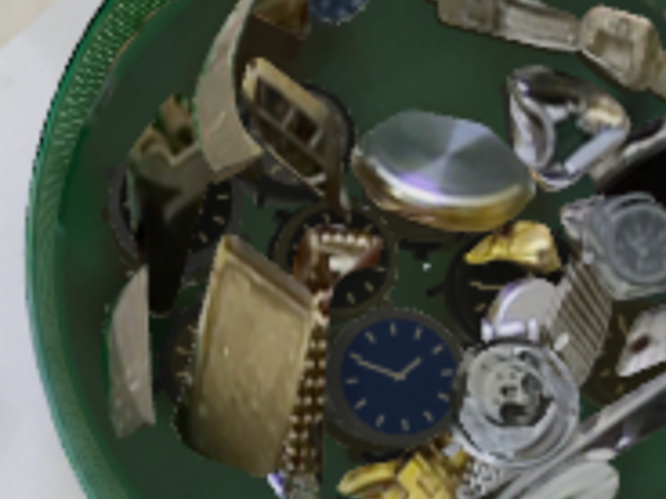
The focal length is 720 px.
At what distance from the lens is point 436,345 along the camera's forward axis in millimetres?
207

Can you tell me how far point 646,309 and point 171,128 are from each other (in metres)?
0.15

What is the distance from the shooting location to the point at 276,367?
0.575ft

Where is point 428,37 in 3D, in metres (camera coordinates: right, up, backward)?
(0.026, 0.065, -0.253)

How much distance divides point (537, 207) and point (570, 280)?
31mm

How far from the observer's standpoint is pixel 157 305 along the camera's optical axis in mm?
177

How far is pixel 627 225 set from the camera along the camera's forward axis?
0.23 metres

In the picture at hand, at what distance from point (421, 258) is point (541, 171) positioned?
0.141 feet

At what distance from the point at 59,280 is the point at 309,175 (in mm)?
79

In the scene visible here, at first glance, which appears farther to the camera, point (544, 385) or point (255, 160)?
point (544, 385)

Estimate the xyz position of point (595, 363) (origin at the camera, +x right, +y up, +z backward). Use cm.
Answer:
(6.9, -3.3, -22.3)

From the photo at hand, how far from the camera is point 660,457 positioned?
24.0cm

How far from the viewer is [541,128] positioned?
0.24m

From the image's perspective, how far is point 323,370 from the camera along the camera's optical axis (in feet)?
0.64

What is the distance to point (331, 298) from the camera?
20.3 cm

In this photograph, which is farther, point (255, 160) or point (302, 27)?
point (302, 27)

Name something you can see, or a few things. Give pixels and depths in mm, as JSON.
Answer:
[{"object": "gold rectangular slab", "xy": [237, 403], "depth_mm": 171}]
